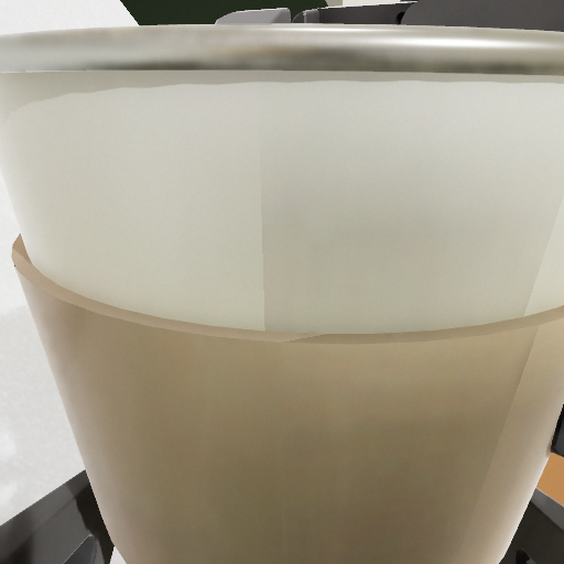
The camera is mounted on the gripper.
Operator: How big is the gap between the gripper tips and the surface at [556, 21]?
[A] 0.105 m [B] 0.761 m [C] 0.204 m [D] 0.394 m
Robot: [A] 0.105 m
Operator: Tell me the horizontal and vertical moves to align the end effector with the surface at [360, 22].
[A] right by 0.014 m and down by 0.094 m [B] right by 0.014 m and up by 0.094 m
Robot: [B] right by 0.014 m and up by 0.094 m
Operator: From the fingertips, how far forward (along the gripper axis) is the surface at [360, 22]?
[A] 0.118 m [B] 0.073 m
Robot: [B] 0.073 m
